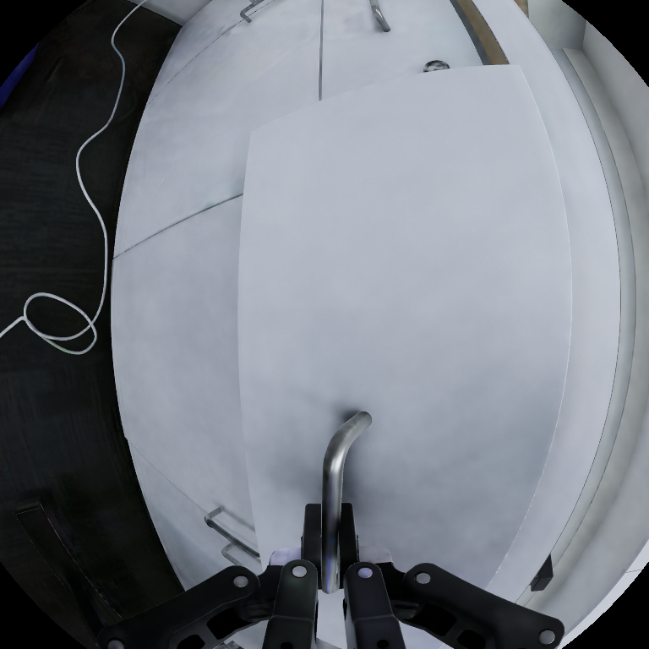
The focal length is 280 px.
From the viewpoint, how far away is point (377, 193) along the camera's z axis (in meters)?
0.104

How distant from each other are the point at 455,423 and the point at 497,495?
0.127ft

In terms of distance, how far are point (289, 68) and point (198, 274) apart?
0.261 meters

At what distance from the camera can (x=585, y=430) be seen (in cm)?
9.4

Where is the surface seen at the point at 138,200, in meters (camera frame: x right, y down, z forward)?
(-0.356, -0.236, 0.409)

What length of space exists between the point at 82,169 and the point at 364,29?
713 millimetres

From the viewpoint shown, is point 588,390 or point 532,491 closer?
point 532,491

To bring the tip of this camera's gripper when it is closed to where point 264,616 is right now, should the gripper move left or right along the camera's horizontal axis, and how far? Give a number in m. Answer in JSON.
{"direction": "left", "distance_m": 0.022}

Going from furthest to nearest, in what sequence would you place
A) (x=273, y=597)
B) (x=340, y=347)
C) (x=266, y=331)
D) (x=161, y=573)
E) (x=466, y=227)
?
(x=161, y=573) → (x=266, y=331) → (x=340, y=347) → (x=466, y=227) → (x=273, y=597)

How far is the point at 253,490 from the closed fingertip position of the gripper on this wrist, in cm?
7.0

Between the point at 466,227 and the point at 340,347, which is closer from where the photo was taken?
the point at 466,227

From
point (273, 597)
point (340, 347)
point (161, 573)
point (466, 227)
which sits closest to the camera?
point (273, 597)

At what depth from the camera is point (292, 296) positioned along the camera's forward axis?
128 millimetres

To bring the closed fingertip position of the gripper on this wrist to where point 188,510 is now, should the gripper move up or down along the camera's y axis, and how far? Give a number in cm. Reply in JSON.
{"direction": "down", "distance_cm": 24.2}

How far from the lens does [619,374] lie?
428mm

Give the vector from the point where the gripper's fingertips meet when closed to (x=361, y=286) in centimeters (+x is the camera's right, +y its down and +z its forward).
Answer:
(1.2, -10.7, 0.1)

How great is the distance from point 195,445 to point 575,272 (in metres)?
0.412

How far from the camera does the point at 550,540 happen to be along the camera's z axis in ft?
0.313

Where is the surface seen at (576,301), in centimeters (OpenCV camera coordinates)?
(12.7, -1.2, 9.8)

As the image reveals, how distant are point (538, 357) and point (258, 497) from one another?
173mm

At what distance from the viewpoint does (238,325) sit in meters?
0.149

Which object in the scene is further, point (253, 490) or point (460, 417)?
point (253, 490)

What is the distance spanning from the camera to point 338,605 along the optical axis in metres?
0.125

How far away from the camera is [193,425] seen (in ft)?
1.024

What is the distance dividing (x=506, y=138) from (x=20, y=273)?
0.799m

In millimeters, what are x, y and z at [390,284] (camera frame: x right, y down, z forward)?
(25, -15, 103)

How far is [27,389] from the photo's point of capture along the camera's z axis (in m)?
0.358
